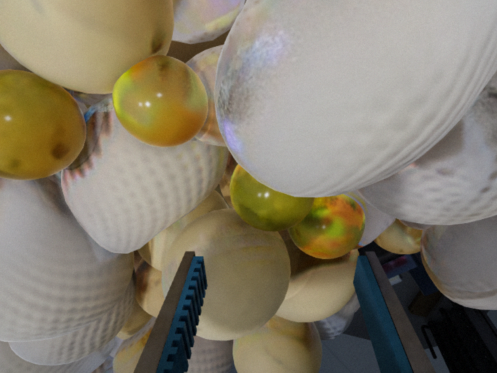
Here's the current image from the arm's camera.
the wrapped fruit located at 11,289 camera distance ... 16.0 centimeters
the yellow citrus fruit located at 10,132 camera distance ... 12.4 centimeters
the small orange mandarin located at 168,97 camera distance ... 13.4 centimeters
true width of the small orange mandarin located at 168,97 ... 4.3 centimeters
